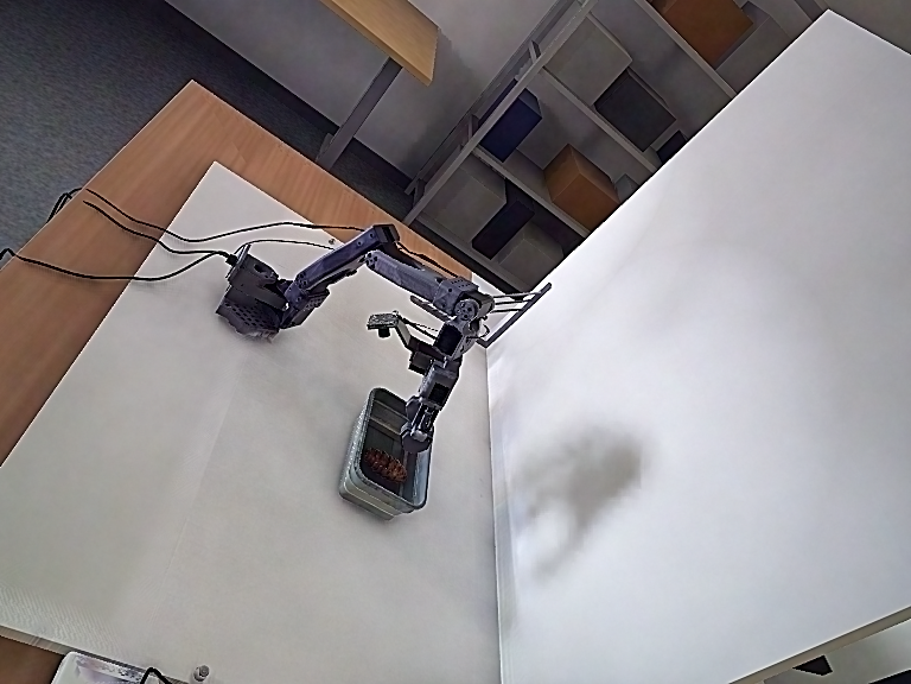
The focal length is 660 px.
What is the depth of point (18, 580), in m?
0.56
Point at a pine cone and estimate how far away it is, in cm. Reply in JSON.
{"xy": [393, 466], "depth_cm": 88.8}
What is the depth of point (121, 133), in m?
2.24
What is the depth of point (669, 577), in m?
0.69
